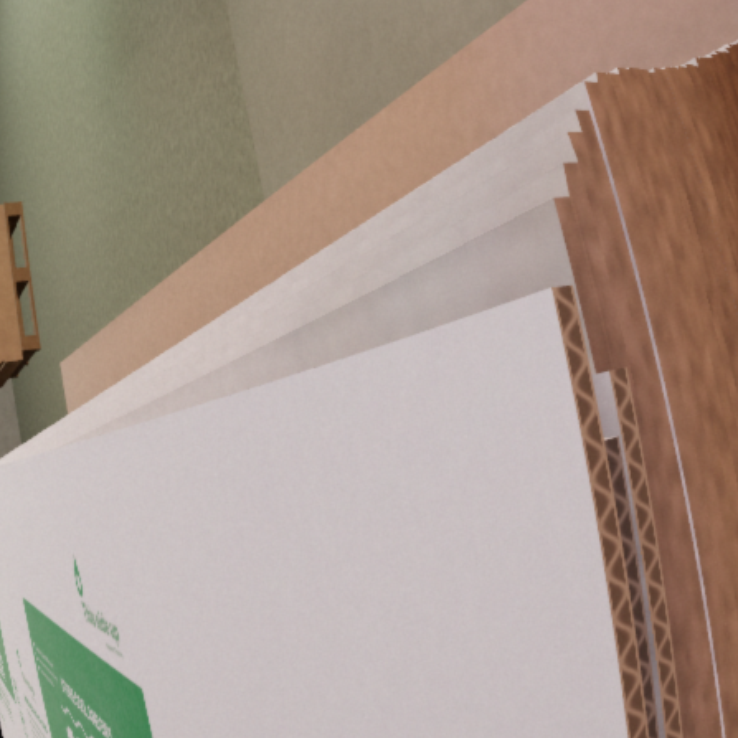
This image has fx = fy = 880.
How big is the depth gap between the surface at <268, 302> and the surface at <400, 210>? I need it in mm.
The surface at <268, 302> sits 67 mm further back.
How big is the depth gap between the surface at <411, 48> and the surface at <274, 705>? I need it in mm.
The surface at <411, 48> sits 1488 mm further back.
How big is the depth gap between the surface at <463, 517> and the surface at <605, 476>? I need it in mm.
The surface at <463, 517> sits 26 mm further back.
